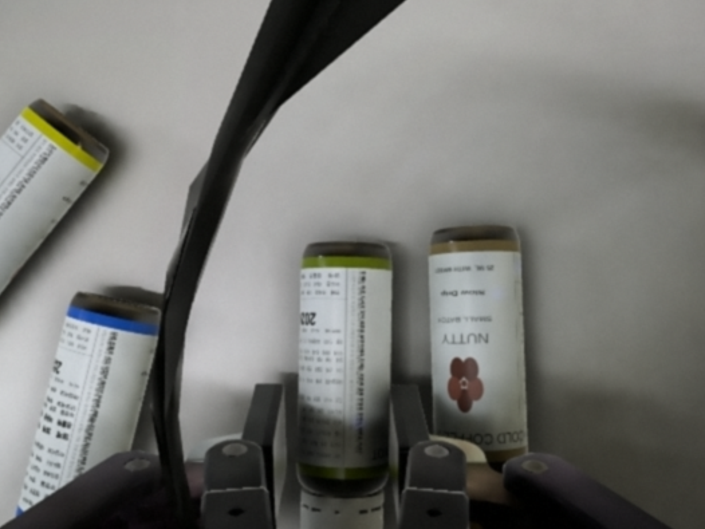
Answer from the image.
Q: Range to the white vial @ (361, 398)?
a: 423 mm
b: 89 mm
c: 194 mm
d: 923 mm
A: c
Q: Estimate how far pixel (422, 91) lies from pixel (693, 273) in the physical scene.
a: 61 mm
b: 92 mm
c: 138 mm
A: b
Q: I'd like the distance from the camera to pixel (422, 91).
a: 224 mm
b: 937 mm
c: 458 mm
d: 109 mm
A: a
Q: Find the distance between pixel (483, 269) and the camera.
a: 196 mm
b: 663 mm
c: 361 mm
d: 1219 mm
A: a
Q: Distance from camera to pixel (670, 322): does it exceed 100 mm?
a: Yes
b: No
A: a
